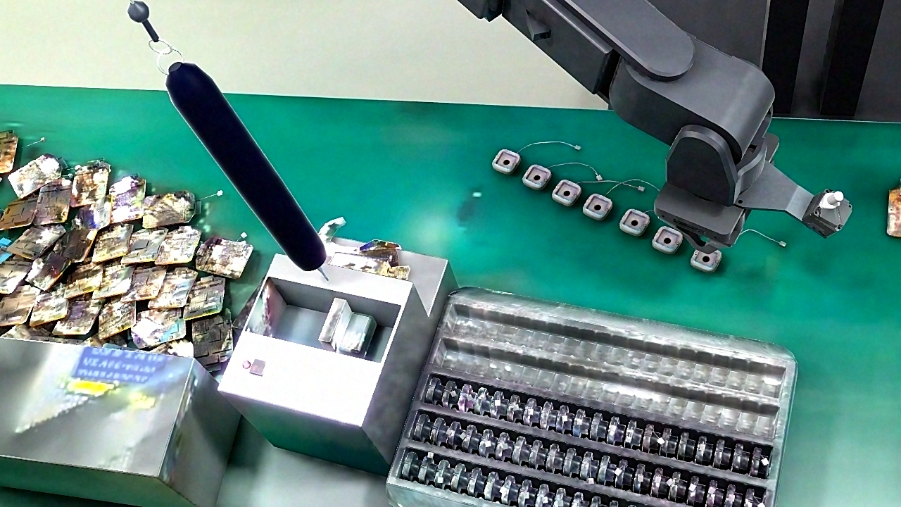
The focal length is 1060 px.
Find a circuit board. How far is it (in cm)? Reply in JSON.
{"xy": [61, 196], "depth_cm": 115.2}
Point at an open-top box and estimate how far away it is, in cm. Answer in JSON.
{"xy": [303, 360], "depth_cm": 85.5}
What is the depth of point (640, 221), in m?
1.016
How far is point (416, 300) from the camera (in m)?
0.889
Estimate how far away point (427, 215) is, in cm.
107.3
